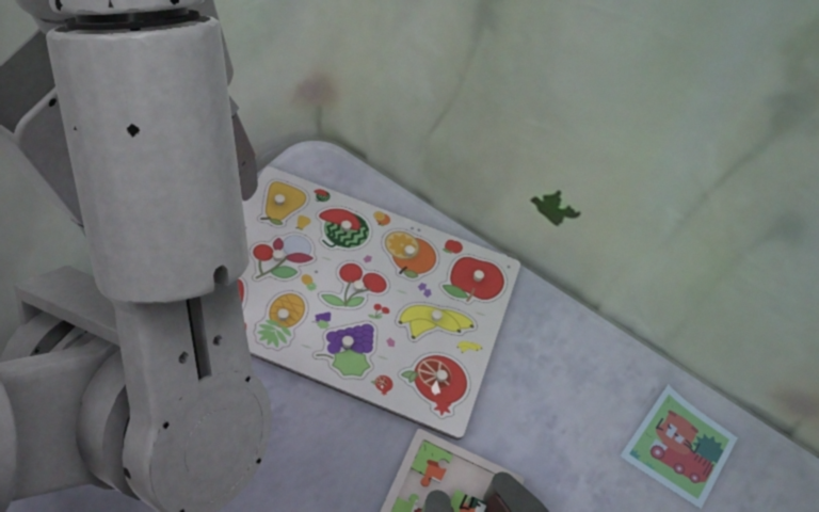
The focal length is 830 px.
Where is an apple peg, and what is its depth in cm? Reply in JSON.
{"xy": [472, 284], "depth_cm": 86.8}
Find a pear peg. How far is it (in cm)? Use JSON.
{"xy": [275, 196], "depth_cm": 88.0}
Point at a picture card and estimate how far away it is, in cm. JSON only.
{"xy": [693, 470], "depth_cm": 79.3}
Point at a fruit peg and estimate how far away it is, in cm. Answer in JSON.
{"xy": [267, 259], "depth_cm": 84.1}
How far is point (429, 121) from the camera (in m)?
0.881
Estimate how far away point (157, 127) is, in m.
0.345
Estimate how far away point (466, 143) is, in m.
0.860
